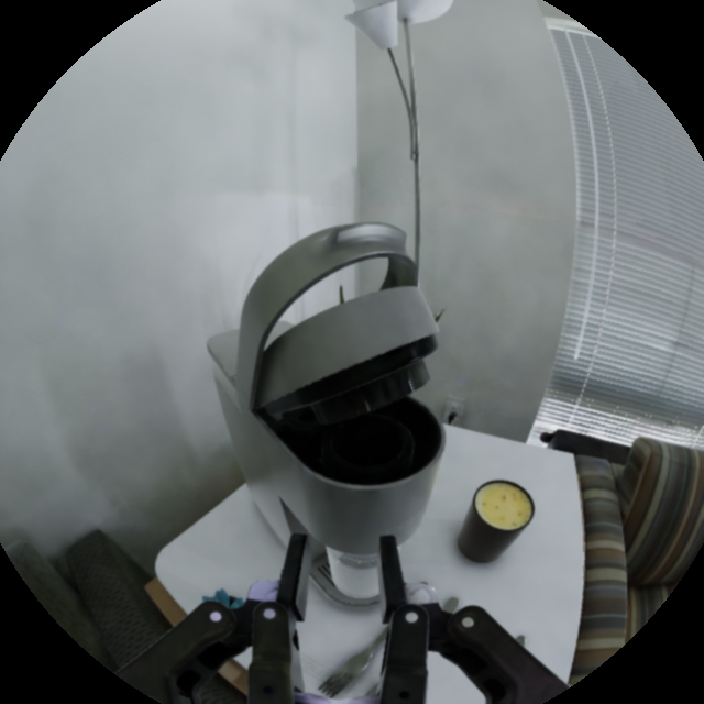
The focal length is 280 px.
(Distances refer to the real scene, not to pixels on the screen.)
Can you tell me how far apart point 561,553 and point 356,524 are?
403 millimetres

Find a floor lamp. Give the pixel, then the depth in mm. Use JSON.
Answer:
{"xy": [391, 42], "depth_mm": 305}

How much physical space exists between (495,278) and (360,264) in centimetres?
49.2

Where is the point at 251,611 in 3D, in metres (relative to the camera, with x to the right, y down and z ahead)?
(-0.035, 0.091, 0.062)

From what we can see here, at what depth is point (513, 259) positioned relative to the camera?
0.720 metres

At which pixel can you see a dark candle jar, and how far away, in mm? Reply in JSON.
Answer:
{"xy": [498, 507], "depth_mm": 282}

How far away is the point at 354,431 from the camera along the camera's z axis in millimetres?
204

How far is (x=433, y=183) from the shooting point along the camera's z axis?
2.483 feet

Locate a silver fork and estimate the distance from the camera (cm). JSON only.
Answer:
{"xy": [359, 661], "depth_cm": 16.3}

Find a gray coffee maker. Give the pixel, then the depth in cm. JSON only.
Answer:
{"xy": [310, 418], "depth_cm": 21.5}

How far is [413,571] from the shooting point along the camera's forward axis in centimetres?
29.0

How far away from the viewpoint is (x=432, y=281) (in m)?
0.885

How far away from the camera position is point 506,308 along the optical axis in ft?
2.573

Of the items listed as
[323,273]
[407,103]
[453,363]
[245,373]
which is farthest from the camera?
[453,363]

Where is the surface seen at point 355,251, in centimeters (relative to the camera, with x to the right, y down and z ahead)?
(0.2, -4.5, 11.8)

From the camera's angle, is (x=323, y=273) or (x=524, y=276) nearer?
(x=323, y=273)

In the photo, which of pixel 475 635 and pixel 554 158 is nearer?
pixel 475 635

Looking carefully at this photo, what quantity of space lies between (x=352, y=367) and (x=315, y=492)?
80mm

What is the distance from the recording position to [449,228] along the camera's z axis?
2.596ft

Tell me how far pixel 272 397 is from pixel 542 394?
3.174ft

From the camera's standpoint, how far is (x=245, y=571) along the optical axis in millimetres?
281
